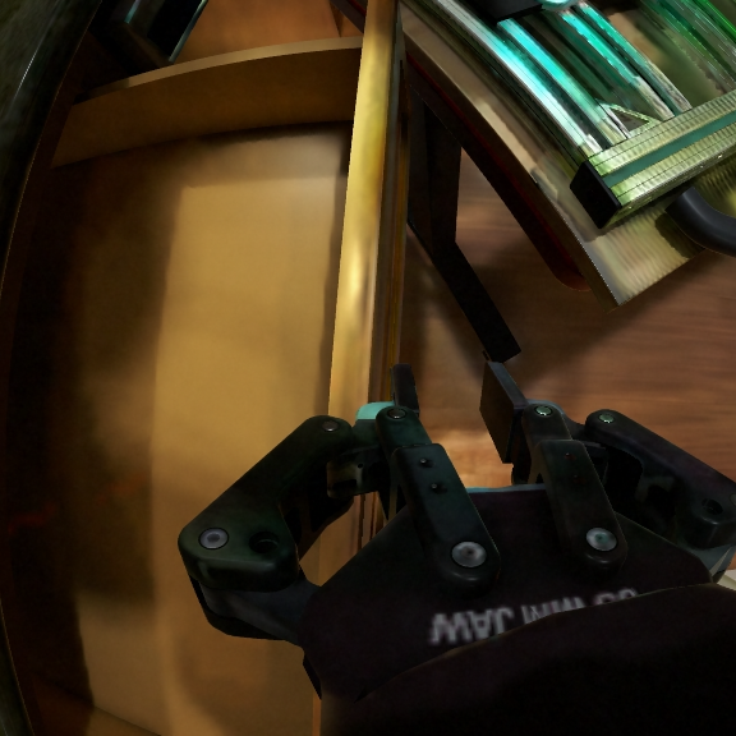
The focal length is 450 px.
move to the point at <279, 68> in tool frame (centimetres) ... left by 9.1, up by 16.2, forward by 17.5
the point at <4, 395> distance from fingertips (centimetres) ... 29.4
